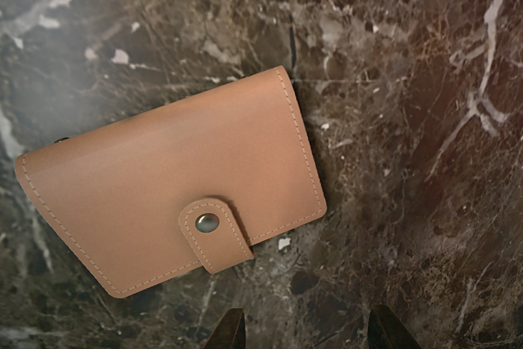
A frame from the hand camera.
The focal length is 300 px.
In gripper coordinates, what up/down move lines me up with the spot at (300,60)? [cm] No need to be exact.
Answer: 7 cm up.
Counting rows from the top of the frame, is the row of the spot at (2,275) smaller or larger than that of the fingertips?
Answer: Smaller.
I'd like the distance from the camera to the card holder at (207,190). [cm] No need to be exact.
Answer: Around 13 cm.
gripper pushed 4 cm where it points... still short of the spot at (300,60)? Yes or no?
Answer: Yes.
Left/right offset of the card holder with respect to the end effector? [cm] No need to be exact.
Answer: 4 cm left.
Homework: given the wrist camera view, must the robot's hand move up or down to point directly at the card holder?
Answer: Up.
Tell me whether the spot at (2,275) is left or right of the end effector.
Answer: Left.
